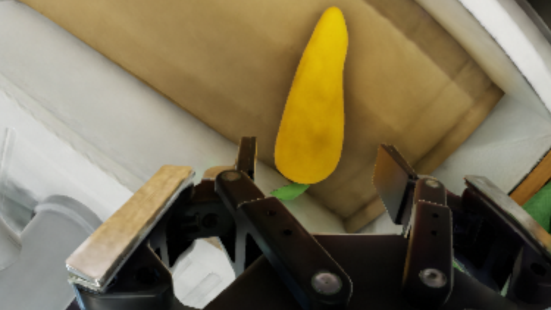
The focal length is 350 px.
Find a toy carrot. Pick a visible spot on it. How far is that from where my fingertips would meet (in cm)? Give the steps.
Where the fingertips would meet: at (316, 154), depth ≈ 16.7 cm
Toy carrot: at (318, 81), depth ≈ 18.0 cm
Ahead = object depth − fingertip depth = 18.0 − 16.7 = 1.3 cm
Right of the fingertips ≈ 0.4 cm
Down from the fingertips ≈ -3.8 cm
Total distance = √(ahead² + right² + down²) = √(1.3² + 0.4² + (-3.8)²) = 4.0 cm
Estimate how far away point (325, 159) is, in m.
0.200
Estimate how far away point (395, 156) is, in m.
0.140
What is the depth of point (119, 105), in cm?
20.6
